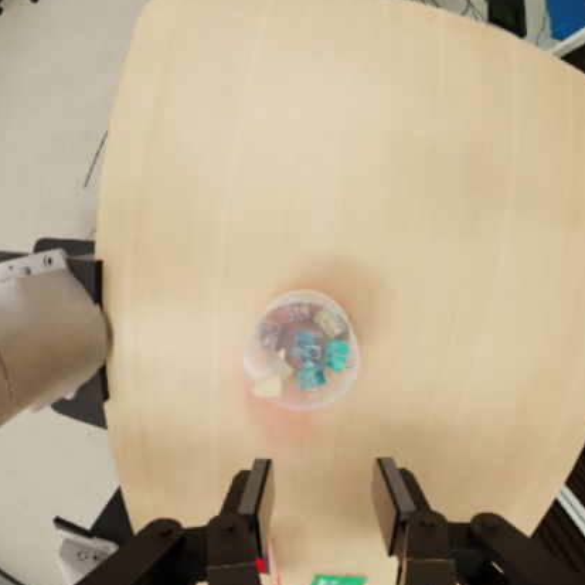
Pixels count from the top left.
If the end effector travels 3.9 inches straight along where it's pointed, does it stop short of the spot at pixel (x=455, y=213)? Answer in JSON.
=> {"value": true}
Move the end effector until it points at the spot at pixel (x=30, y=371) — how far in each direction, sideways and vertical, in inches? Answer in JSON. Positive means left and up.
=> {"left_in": 9.8, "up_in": 0.2}
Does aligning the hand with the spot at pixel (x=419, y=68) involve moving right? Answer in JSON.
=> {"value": true}
